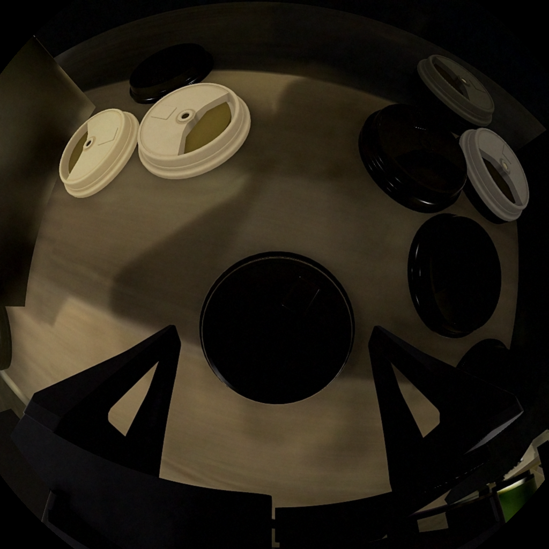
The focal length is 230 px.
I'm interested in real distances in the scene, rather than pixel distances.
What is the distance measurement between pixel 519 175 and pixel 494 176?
44mm

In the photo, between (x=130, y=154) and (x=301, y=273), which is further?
(x=130, y=154)

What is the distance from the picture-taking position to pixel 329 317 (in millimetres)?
120

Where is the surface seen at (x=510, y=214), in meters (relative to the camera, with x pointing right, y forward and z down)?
(0.203, 0.123, -0.051)

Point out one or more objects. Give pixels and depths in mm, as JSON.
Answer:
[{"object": "white lid", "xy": [505, 187], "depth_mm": 121}, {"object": "black lid", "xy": [435, 268], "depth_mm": 132}]

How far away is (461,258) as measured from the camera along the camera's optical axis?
13.3 cm

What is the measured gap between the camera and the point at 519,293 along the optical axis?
0.132 meters

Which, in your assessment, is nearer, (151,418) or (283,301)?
(151,418)

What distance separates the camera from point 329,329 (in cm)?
12.0

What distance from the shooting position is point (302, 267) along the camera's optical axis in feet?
0.401

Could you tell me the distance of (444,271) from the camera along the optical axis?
13.2 centimetres

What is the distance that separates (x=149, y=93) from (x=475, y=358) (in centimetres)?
35.2

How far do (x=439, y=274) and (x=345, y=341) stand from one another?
0.275ft

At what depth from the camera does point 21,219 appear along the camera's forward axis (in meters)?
0.121

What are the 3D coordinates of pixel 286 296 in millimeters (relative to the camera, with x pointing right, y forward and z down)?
(6, 121, 11)

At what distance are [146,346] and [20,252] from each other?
0.676 feet

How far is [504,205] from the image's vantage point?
0.118 m
